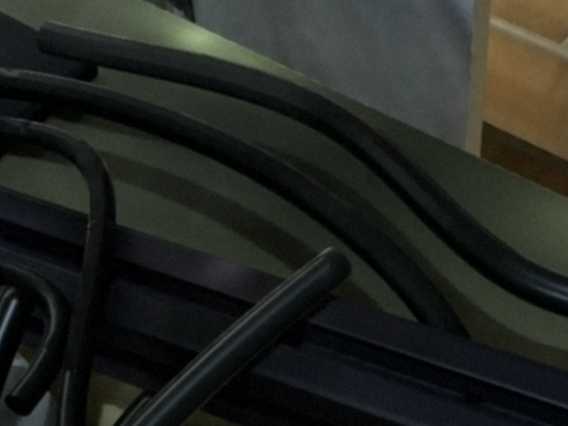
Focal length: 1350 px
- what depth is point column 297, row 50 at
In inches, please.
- Depth: 47.9 inches.
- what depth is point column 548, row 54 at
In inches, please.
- Depth: 48.3 inches.
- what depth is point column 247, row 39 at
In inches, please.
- Depth: 50.4 inches.
